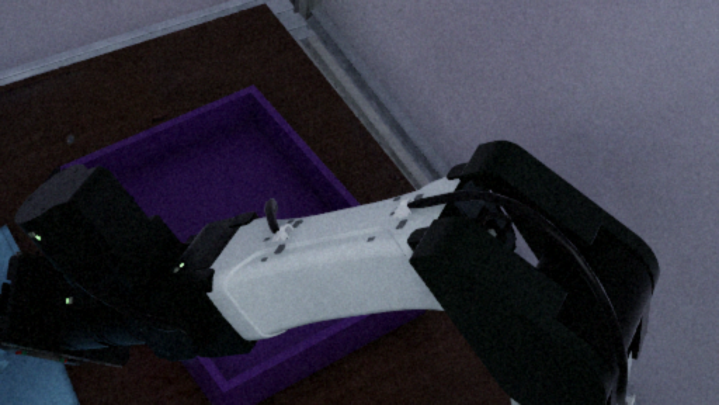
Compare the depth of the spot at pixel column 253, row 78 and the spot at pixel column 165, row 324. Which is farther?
The spot at pixel column 253, row 78.
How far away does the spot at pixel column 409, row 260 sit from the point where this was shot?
Approximately 26.1 in.
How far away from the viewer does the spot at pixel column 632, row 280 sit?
Approximately 27.4 in.
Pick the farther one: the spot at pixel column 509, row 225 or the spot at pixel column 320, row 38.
The spot at pixel column 320, row 38.
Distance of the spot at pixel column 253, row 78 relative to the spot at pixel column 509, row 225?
Approximately 28.3 in.
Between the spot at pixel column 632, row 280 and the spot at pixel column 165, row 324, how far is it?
Approximately 11.3 in.
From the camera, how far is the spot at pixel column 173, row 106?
Approximately 52.5 in.
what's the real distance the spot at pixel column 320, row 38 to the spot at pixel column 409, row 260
Approximately 32.8 in.
